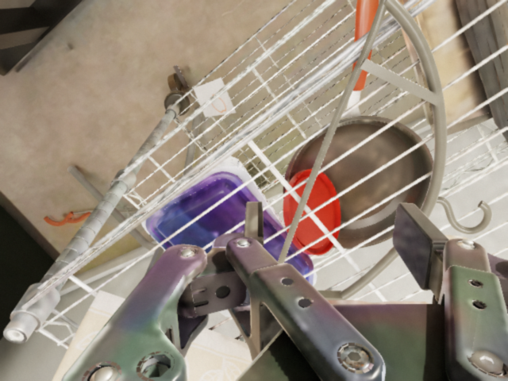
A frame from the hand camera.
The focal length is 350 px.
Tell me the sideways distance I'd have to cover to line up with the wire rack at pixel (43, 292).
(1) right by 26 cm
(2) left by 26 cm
(2)

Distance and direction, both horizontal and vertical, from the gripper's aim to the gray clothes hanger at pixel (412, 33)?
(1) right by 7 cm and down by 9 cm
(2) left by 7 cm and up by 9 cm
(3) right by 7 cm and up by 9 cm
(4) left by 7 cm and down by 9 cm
(3)

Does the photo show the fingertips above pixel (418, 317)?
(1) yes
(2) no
(1)

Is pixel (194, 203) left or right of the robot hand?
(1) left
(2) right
(1)

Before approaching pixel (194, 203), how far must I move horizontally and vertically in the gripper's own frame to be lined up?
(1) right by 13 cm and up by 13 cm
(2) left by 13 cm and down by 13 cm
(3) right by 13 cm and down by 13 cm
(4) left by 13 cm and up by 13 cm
(2)

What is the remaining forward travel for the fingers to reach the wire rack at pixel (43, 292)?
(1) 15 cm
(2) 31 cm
(1)

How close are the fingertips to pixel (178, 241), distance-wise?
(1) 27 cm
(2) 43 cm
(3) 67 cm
(2)

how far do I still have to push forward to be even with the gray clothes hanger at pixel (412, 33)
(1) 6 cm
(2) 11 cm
(2)

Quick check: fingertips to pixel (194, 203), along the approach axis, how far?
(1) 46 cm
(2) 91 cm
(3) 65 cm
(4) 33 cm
(4)

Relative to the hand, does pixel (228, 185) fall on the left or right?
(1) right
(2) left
(2)

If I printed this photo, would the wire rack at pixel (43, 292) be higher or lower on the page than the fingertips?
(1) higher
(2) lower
(2)

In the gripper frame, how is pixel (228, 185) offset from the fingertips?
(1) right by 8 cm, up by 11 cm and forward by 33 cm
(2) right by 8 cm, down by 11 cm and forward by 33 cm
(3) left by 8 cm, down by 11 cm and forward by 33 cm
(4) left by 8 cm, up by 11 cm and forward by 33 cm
(3)

